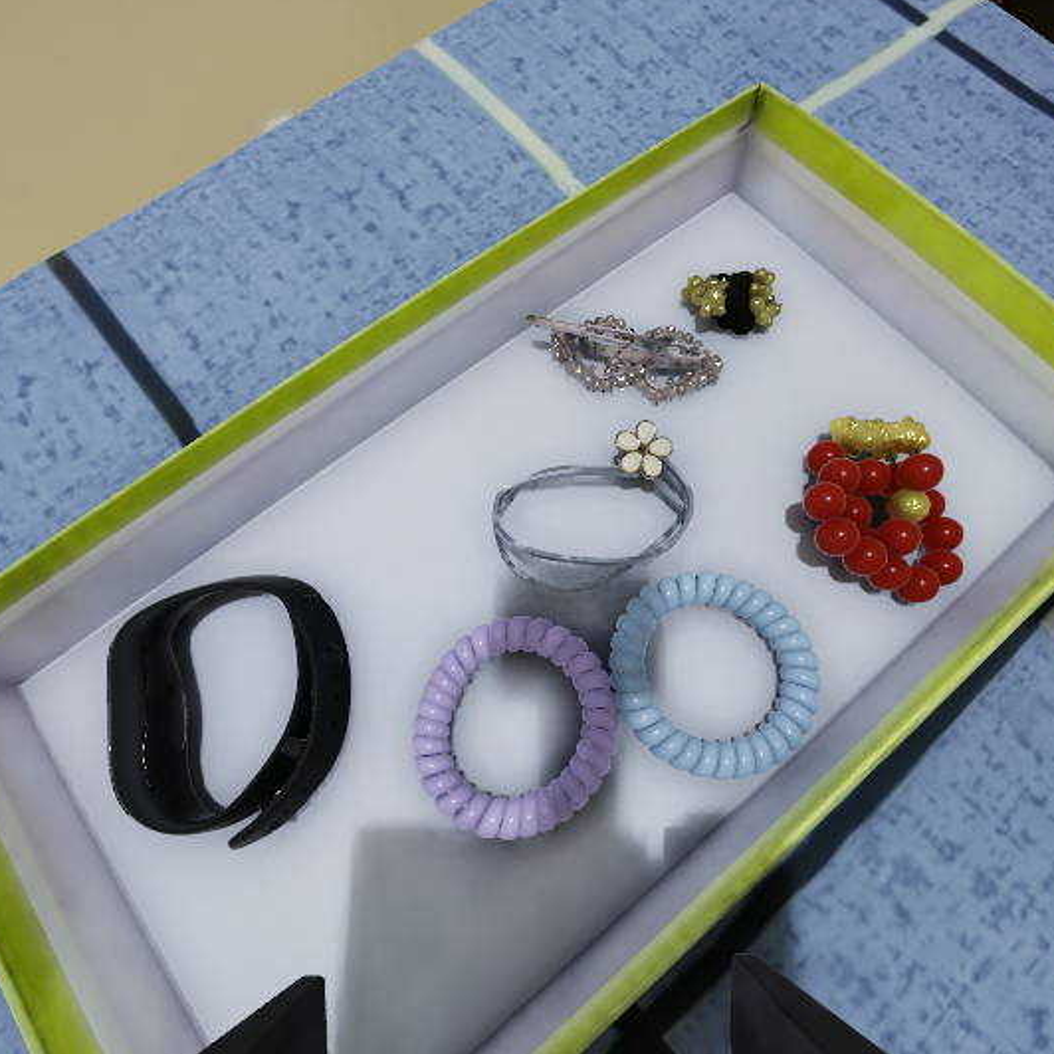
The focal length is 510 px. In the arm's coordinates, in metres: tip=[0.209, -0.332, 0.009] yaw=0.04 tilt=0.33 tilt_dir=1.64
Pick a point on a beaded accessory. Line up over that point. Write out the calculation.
Beaded accessory: pixel (743, 286)
Spot straight below the gripper: (538, 872)
Offset right in the picture ≈ 0.063 m
Offset up in the picture ≈ 0.167 m
Picture right, in the arm's axes = (cos(yaw), sin(yaw)) = (cos(0.04), sin(0.04)) = (0.999, 0.040)
Picture up, in the arm's axes = (-sin(yaw), cos(yaw)) = (-0.040, 0.999)
Move = offset right × picture right + offset up × picture up = 0.063 × (0.999, 0.040) + 0.167 × (-0.040, 0.999) = (0.056, 0.169) m
New position = tip + move = (0.209, -0.332) + (0.056, 0.169) = (0.265, -0.163) m
Distance to move = √(0.056² + 0.169²) = 0.178 m
Lined up before the move (within 0.02 m)? 0.178 ≥ 0.02, so no
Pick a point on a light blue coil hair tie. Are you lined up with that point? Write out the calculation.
Light blue coil hair tie: pixel (732, 755)
Spot straight below the gripper: (538, 872)
Offset right in the picture ≈ 0.048 m
Offset up in the picture ≈ 0.029 m
Picture right, in the arm's axes = (cos(yaw), sin(yaw)) = (cos(0.04), sin(0.04)) = (0.999, 0.040)
Picture up, in the arm's axes = (-sin(yaw), cos(yaw)) = (-0.040, 0.999)
Move = offset right × picture right + offset up × picture up = 0.048 × (0.999, 0.040) + 0.029 × (-0.040, 0.999) = (0.047, 0.031) m
New position = tip + move = (0.209, -0.332) + (0.047, 0.031) = (0.256, -0.301) m
Distance to move = √(0.047² + 0.031²) = 0.056 m
Lined up (within 0.02 m)? 0.056 ≥ 0.02, so no
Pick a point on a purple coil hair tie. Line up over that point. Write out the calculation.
Purple coil hair tie: pixel (482, 815)
Spot straight below the gripper: (538, 872)
Offset right in the picture ≈ -0.014 m
Offset up in the picture ≈ 0.014 m
Picture right, in the arm's axes = (cos(yaw), sin(yaw)) = (cos(0.04), sin(0.04)) = (0.999, 0.040)
Picture up, in the arm's axes = (-sin(yaw), cos(yaw)) = (-0.040, 0.999)
Move = offset right × picture right + offset up × picture up = -0.014 × (0.999, 0.040) + 0.014 × (-0.040, 0.999) = (-0.015, 0.013) m
New position = tip + move = (0.209, -0.332) + (-0.015, 0.013) = (0.194, -0.319) m
Distance to move = √((-0.015)² + 0.013²) = 0.01985 m
Lined up before the move (within 0.02 m)? 0.01985 < 0.02, so yes
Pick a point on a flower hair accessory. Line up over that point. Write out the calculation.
Flower hair accessory: pixel (650, 452)
Spot straight below the gripper: (538, 872)
Offset right in the picture ≈ 0.031 m
Offset up in the picture ≈ 0.110 m
Picture right, in the arm's axes = (cos(yaw), sin(yaw)) = (cos(0.04), sin(0.04)) = (0.999, 0.040)
Picture up, in the arm's axes = (-sin(yaw), cos(yaw)) = (-0.040, 0.999)
Move = offset right × picture right + offset up × picture up = 0.031 × (0.999, 0.040) + 0.110 × (-0.040, 0.999) = (0.027, 0.111) m
New position = tip + move = (0.209, -0.332) + (0.027, 0.111) = (0.236, -0.221) m
Distance to move = √(0.027² + 0.111²) = 0.114 m
Lined up before the move (within 0.02 m)? 0.114 ≥ 0.02, so no
